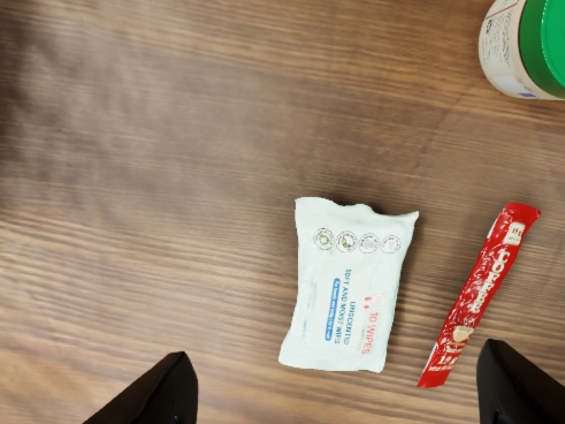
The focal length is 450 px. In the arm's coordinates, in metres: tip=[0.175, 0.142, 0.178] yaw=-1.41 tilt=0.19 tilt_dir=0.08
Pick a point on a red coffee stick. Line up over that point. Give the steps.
Red coffee stick: at (505, 252)
Spot straight below the gripper: (320, 189)
Gap right in the picture ≈ 0.125 m
Gap up in the picture ≈ -0.042 m
Picture right, in the arm's axes = (cos(yaw), sin(yaw)) = (cos(-1.41), sin(-1.41)) = (0.160, -0.987)
Picture up, in the arm's axes = (-sin(yaw), cos(yaw)) = (0.987, 0.160)
Move = gap right × picture right + gap up × picture up = 0.125 × (0.160, -0.987) + (-0.042) × (0.987, 0.160) = (-0.021, -0.130) m
Target = tip + move = (0.175, 0.142) + (-0.021, -0.130) = (0.154, 0.012) m
Length of the move = √((-0.021)² + (-0.130)²) = 0.132 m
Lined up to begin with (within 0.02 m)? 0.132 ≥ 0.02, so no
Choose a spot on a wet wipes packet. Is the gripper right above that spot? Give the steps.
Wet wipes packet: at (335, 292)
Spot straight below the gripper: (320, 189)
Gap right in the picture ≈ 0.009 m
Gap up in the picture ≈ -0.063 m
Picture right, in the arm's axes = (cos(yaw), sin(yaw)) = (cos(-1.41), sin(-1.41)) = (0.160, -0.987)
Picture up, in the arm's axes = (-sin(yaw), cos(yaw)) = (0.987, 0.160)
Move = gap right × picture right + gap up × picture up = 0.009 × (0.160, -0.987) + (-0.063) × (0.987, 0.160) = (-0.061, -0.019) m
Target = tip + move = (0.175, 0.142) + (-0.061, -0.019) = (0.114, 0.123) m
Length of the move = √((-0.061)² + (-0.019)²) = 0.064 m
Lined up (within 0.02 m)? 0.064 ≥ 0.02, so no
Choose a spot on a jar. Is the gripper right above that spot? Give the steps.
Jar: at (504, 32)
Spot straight below the gripper: (320, 189)
Gap right in the picture ≈ 0.094 m
Gap up in the picture ≈ 0.089 m
Picture right, in the arm's axes = (cos(yaw), sin(yaw)) = (cos(-1.41), sin(-1.41)) = (0.160, -0.987)
Picture up, in the arm's axes = (-sin(yaw), cos(yaw)) = (0.987, 0.160)
Move = gap right × picture right + gap up × picture up = 0.094 × (0.160, -0.987) + 0.089 × (0.987, 0.160) = (0.103, -0.079) m
Target = tip + move = (0.175, 0.142) + (0.103, -0.079) = (0.278, 0.063) m
Length of the move = √(0.103² + (-0.079)²) = 0.130 m
Lined up (within 0.02 m)? 0.130 ≥ 0.02, so no
